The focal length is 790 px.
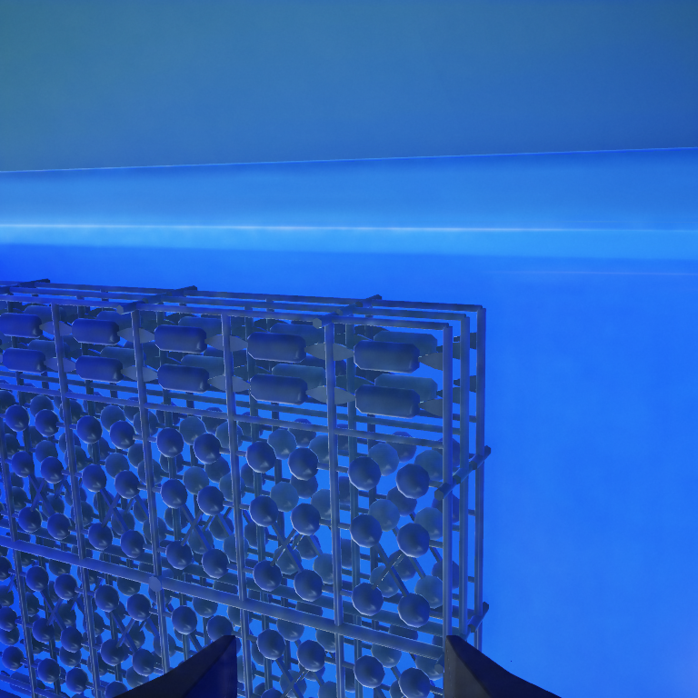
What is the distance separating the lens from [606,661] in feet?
0.681

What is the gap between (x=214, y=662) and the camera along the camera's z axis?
0.492 ft

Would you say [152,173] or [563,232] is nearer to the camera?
[563,232]

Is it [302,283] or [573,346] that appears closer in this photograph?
[573,346]

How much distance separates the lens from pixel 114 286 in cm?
24.8

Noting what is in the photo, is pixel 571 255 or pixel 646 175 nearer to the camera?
pixel 646 175

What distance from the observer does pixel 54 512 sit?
0.841 ft

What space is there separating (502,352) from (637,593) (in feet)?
0.230

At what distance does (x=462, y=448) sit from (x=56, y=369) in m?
0.128

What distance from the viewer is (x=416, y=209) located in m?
0.124

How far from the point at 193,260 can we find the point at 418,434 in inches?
3.39

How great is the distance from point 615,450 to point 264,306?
3.86 inches

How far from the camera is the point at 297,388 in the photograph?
0.201 metres

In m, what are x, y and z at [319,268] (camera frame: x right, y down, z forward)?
(-0.008, -0.023, 0.220)

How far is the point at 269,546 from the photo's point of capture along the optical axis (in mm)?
250

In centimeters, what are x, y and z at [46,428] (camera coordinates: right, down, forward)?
(-9.4, 2.5, 24.5)

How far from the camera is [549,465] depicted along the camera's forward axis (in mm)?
203
